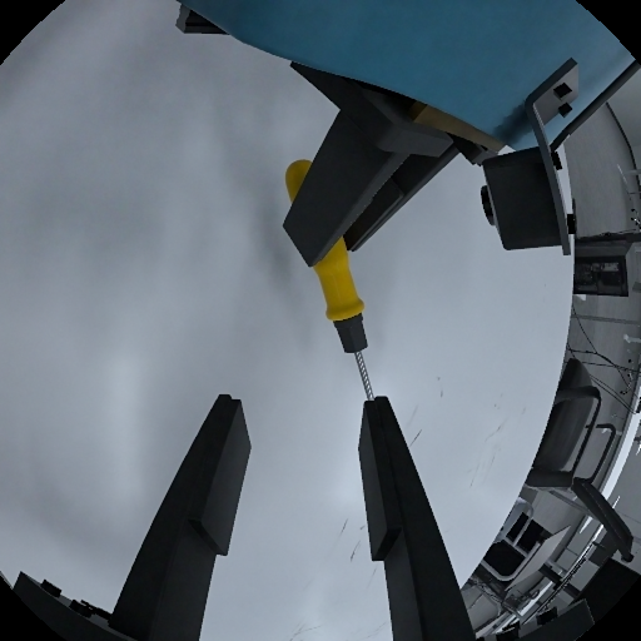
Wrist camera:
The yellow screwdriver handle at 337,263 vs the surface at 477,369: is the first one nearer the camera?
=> Yes
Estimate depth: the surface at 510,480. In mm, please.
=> That's 294 mm.
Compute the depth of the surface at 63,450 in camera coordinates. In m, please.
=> The camera is 0.135 m from the surface at 63,450.
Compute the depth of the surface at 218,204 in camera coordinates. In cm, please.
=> 15.9 cm, roughly.
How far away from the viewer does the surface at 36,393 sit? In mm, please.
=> Maybe 127 mm.
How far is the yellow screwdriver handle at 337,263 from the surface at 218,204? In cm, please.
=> Roughly 9.4 cm in a straight line.
